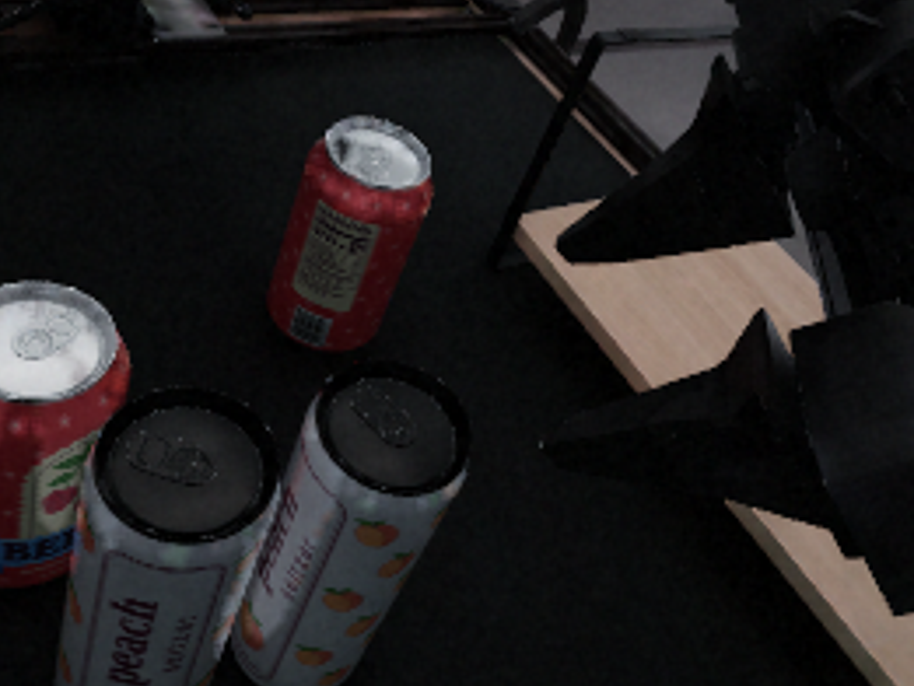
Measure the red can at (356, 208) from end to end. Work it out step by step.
True size ≈ 13.0 cm
Endpoints: (301, 346), (391, 122)
Size in the image = √((391 − 301)² + (346 − 122)²) = 241 px
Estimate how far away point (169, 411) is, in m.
0.305
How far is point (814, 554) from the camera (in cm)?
49.8
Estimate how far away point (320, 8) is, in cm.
80.5
